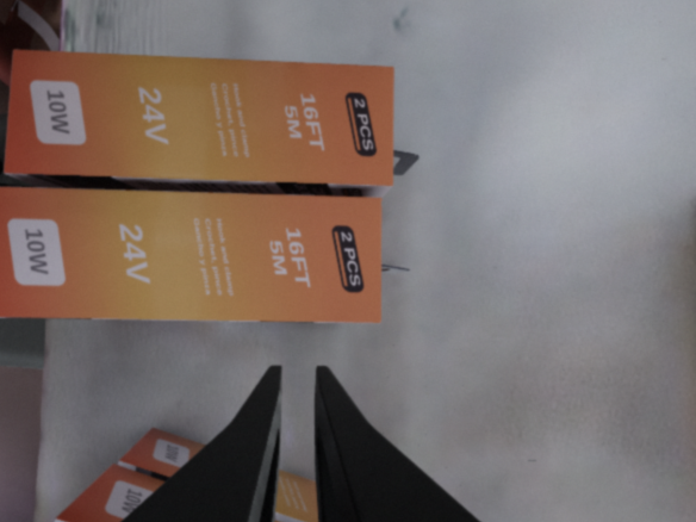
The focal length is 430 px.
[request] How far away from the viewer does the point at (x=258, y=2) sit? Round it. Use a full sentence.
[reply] The point at (x=258, y=2) has a depth from the camera of 29 cm.
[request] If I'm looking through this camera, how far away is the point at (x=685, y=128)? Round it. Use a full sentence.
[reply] Measured from the camera, the point at (x=685, y=128) is 33 cm away.
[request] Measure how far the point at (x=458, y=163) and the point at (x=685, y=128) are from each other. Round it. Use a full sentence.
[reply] The point at (x=458, y=163) and the point at (x=685, y=128) sit about 17 cm from each other.
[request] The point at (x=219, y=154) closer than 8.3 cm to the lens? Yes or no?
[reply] No.
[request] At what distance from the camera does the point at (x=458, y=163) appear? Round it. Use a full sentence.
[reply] The image puts the point at (x=458, y=163) at a depth of 30 cm.
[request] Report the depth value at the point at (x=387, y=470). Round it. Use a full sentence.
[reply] The camera's distance to the point at (x=387, y=470) comes out to 7 cm.
